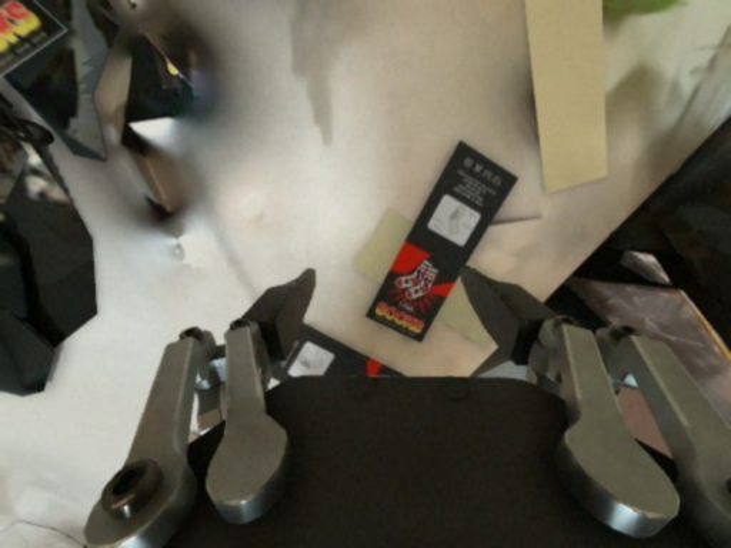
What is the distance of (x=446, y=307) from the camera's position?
0.742 ft

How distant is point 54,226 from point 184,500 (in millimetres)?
280

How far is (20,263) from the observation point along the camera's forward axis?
177mm

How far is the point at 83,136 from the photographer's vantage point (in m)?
0.162

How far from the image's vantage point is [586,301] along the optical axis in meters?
0.271

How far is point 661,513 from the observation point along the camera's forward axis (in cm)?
2.6

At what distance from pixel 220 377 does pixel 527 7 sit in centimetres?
32.6

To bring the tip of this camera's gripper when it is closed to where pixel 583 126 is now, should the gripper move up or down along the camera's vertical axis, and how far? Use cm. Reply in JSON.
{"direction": "up", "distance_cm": 13.2}

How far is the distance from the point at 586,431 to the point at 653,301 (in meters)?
0.364

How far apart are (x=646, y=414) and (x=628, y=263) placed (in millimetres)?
1320

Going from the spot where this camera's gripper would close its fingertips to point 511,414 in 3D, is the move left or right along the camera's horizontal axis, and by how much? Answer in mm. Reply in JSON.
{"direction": "right", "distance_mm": 16}

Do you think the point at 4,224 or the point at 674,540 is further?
the point at 4,224

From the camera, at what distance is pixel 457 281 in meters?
0.222

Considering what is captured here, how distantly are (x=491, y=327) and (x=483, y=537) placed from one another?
0.243ft

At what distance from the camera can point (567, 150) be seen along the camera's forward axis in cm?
20.6

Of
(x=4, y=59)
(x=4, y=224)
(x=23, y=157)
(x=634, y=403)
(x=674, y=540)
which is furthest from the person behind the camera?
(x=634, y=403)

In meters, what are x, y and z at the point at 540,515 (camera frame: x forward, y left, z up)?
(0.031, -0.024, -0.033)

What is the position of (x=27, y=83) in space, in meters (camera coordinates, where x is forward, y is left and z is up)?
(0.147, 0.221, 0.125)

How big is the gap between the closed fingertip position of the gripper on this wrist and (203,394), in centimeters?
10.3

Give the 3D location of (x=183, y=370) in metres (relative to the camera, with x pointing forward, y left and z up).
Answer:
(0.048, 0.039, -0.021)

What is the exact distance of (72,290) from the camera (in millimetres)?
193

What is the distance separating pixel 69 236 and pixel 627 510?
322 mm

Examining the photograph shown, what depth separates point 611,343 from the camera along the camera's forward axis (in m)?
0.061

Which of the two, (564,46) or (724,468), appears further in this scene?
(564,46)

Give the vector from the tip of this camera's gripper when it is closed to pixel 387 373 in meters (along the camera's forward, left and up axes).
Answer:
(0.092, -0.011, -0.105)

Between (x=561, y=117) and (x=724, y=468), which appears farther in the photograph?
(x=561, y=117)

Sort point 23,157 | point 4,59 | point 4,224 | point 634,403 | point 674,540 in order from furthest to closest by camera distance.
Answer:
point 634,403 > point 4,224 > point 23,157 > point 4,59 > point 674,540
